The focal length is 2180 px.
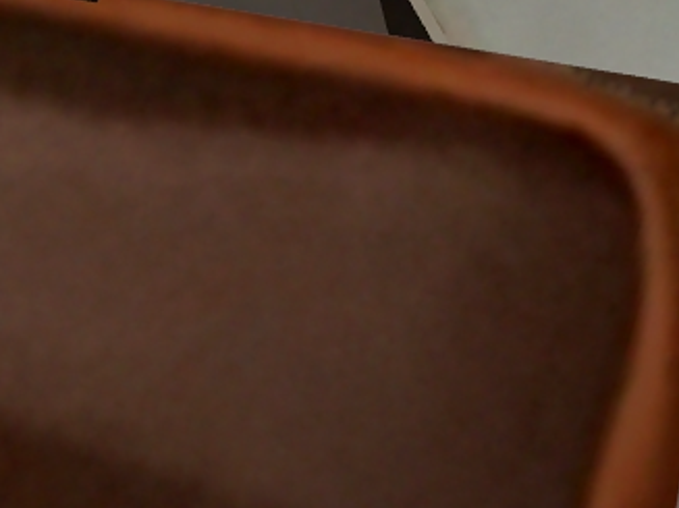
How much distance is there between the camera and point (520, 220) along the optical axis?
0.750ft

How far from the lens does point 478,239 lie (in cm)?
22.9

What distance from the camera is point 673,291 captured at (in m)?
0.223

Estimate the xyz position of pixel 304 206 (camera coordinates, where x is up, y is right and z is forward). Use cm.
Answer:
(0.5, -0.4, 23.3)

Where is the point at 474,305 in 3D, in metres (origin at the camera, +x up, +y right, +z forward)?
(-0.005, 0.014, 0.226)

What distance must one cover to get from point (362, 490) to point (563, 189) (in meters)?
0.038

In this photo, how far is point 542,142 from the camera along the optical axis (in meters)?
0.232

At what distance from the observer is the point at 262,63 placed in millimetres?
241

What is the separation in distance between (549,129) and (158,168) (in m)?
0.042

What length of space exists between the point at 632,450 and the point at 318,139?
48 millimetres

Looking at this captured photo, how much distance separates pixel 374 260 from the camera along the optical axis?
229 mm

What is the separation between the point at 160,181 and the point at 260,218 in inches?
0.48

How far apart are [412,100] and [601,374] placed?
0.123ft

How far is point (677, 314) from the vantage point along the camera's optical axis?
22.2 cm

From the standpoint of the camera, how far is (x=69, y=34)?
0.246 m

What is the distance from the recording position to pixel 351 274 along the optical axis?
9.02 inches

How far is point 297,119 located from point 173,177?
15 millimetres

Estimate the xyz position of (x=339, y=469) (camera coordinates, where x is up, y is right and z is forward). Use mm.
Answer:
(-22, 0, 221)
